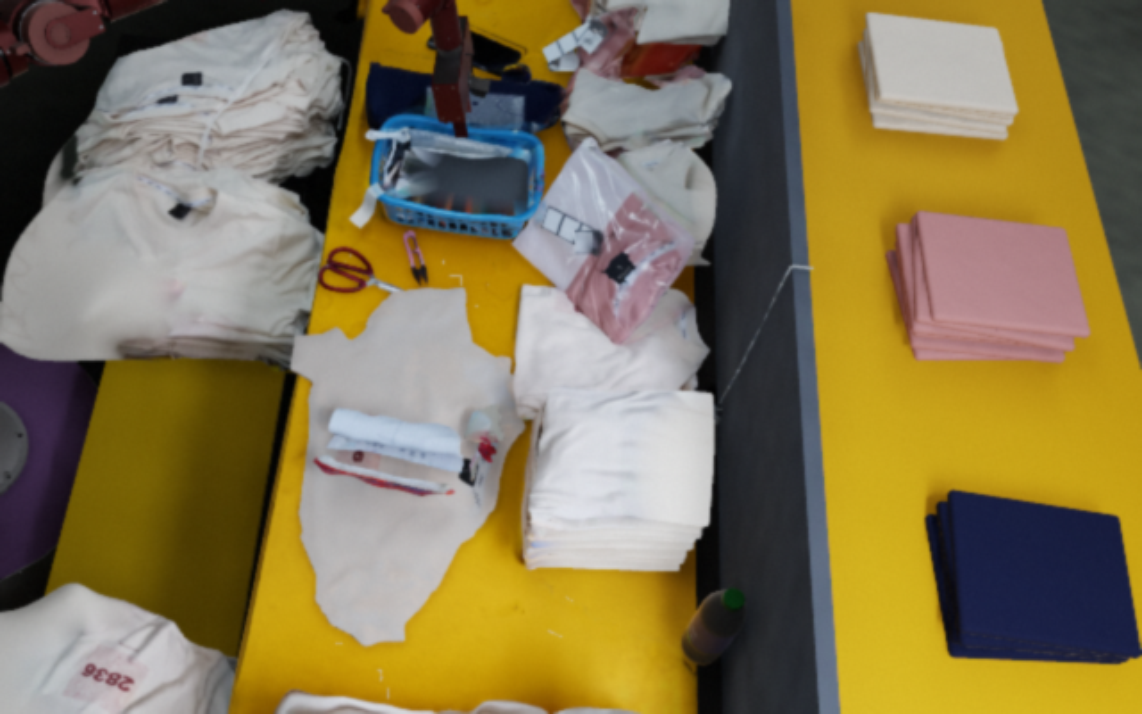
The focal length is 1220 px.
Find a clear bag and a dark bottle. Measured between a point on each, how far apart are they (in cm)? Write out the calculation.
Clear bag: pixel (632, 236), depth ≈ 204.8 cm
Dark bottle: pixel (702, 645), depth ≈ 175.3 cm
Offset in the image plane ≈ 62.2 cm
Depth offset = 204.8 - 175.3 = 29.5 cm
Distance = √(offset in the image plane² + depth offset²) = √(62.2² + 29.5²) = 68.8 cm
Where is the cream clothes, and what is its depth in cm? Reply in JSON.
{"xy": [609, 104], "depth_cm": 226.2}
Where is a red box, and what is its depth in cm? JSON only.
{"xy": [650, 52], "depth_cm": 239.5}
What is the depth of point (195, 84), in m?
2.45
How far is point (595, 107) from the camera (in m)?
2.25
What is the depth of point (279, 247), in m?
2.33
